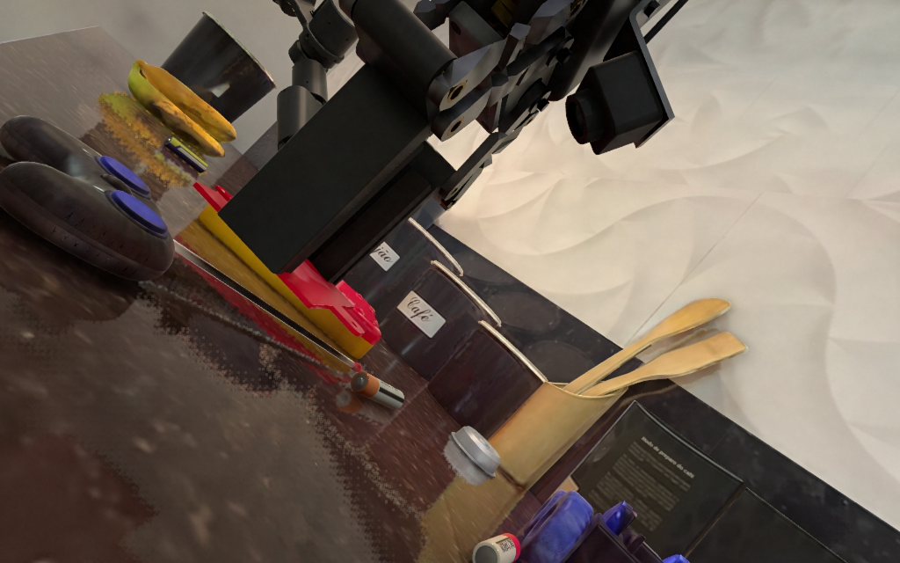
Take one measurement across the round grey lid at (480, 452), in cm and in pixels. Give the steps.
Physical size ≈ 4.7 cm
Opposite edges: (458, 430), (496, 468)
Size in the image = √((496 - 458)² + (468 - 430)²) = 54 px
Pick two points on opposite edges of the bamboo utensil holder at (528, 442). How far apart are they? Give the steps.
Physical size ≈ 6.6 cm
Opposite edges: (531, 395), (577, 440)
Size in the image = √((577 - 531)² + (440 - 395)²) = 64 px
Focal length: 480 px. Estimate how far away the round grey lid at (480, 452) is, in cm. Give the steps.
Depth = focal length · physical size / size in the image = 480 · 4.7 / 54 = 41.8 cm
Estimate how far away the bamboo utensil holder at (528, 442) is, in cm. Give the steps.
Depth = focal length · physical size / size in the image = 480 · 6.6 / 64 = 49.5 cm
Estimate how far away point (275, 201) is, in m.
0.128
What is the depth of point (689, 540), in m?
0.381
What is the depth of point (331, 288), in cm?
17.7
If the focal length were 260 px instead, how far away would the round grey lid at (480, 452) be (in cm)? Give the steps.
Depth = focal length · physical size / size in the image = 260 · 4.7 / 54 = 22.6 cm
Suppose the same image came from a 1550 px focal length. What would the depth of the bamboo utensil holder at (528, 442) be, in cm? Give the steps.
Depth = focal length · physical size / size in the image = 1550 · 6.6 / 64 = 159.8 cm
